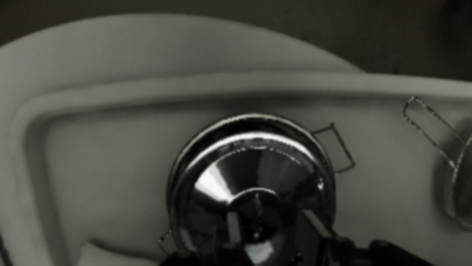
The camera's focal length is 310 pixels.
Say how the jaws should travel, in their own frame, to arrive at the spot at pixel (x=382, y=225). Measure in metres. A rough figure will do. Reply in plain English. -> Looks like 0.11 m right, 0.03 m down and 0.05 m forward.
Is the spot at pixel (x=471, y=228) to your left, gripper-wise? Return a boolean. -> False
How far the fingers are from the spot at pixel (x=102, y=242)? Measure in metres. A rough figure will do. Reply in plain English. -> 0.13 m from the fingertips.
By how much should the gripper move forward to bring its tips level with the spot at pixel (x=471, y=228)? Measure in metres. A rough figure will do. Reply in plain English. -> Approx. 0.02 m.
